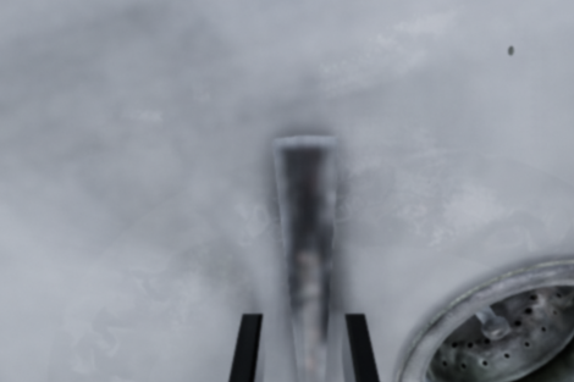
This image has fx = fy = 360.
> What advance is still needed to bring the fingertips level with the surface at (126, 79)? (Unit: m)
0.007 metres
> how far is the surface at (225, 77) off the gripper centerline, left or right? (Unit: m)
left 0.022 metres
> By how much should the gripper move forward to bring its tips level with the surface at (28, 250)? (Unit: m)
0.010 metres
> Need the left-right offset of the surface at (126, 79) wrt the fingertips. (Unit: m)
left 0.047 metres
> The surface at (28, 250), left of the hand or right of it?
left
> What's the remaining forward stroke to the surface at (225, 77)? (Unit: m)
0.011 metres
